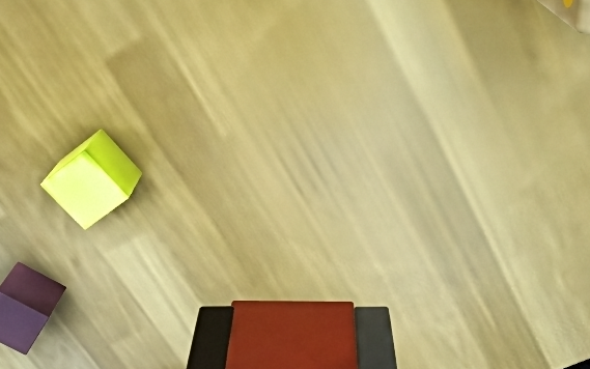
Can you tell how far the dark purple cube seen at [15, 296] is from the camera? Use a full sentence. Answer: The estimated depth of the dark purple cube seen at [15, 296] from the camera is 332 mm.
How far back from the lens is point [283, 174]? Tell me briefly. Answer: The distance from the camera to point [283, 174] is 328 mm.
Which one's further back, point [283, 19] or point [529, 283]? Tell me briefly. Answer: For point [283, 19] versus point [529, 283], the deeper object is point [529, 283].
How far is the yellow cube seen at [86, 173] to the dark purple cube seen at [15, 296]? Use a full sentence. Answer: The estimated distance from the dark purple cube seen at [15, 296] to the yellow cube seen at [86, 173] is 73 mm.
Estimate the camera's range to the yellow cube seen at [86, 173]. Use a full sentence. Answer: The yellow cube seen at [86, 173] is at a depth of 303 mm.
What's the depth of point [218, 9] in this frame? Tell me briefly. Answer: Point [218, 9] sits 299 mm from the camera.
